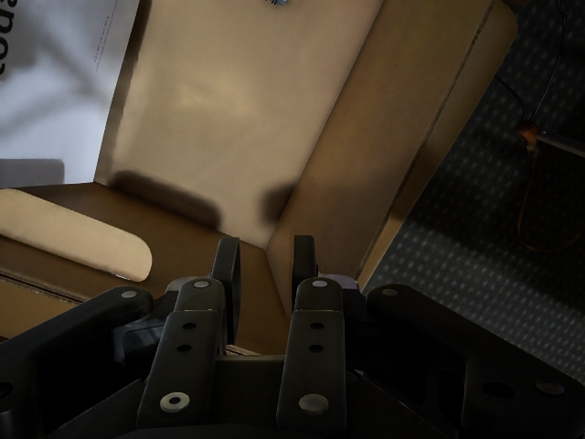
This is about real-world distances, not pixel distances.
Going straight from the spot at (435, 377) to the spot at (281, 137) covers 43.2 centimetres.
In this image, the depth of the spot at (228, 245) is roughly 18.8 centimetres.
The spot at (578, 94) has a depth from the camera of 117.8 centimetres.
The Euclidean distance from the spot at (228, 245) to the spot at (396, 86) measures 24.2 centimetres.
